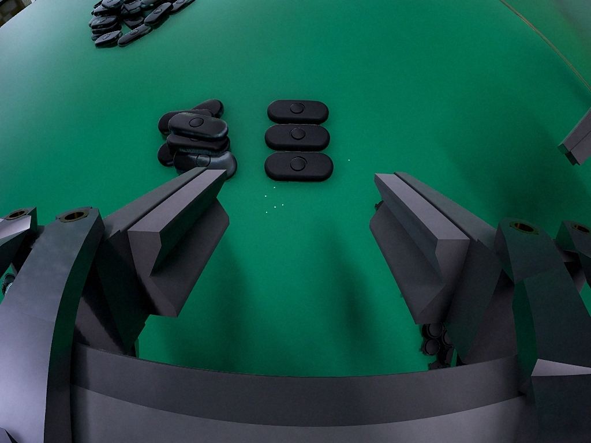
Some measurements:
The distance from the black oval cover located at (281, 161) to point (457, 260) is 0.151m.
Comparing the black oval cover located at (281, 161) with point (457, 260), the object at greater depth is the black oval cover located at (281, 161).
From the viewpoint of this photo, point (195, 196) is 0.074m away.
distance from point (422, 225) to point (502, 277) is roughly 0.022m
